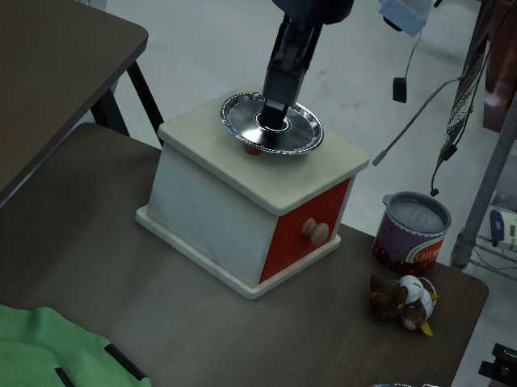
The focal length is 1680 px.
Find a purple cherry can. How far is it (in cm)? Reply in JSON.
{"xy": [397, 247], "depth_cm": 162.5}
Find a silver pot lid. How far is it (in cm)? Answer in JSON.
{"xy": [297, 132], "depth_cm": 154.9}
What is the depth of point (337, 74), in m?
3.377
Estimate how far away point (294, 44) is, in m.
1.457
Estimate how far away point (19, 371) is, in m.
1.381
